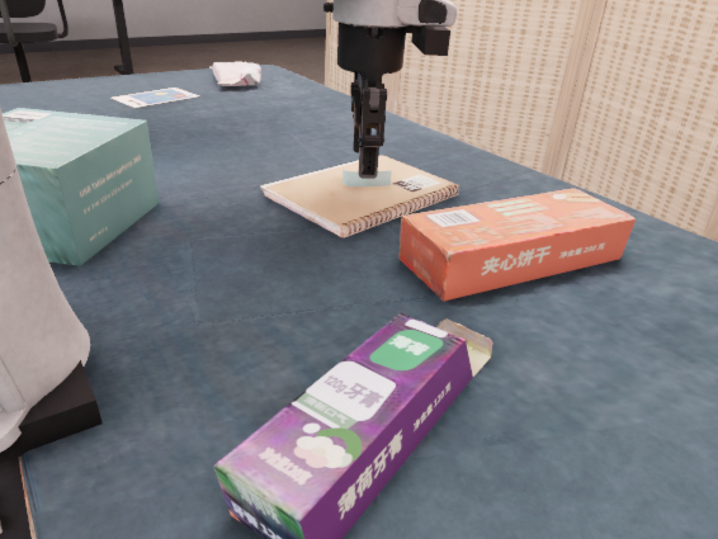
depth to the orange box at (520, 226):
55.2 cm
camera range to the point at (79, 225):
53.4 cm
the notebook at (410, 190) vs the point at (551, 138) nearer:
the notebook at (410, 190)
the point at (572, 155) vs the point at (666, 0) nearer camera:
the point at (666, 0)
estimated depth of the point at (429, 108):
161.0 cm
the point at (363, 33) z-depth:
59.2 cm
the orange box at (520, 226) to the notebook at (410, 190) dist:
20.1 cm
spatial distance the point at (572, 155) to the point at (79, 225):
129.9 cm
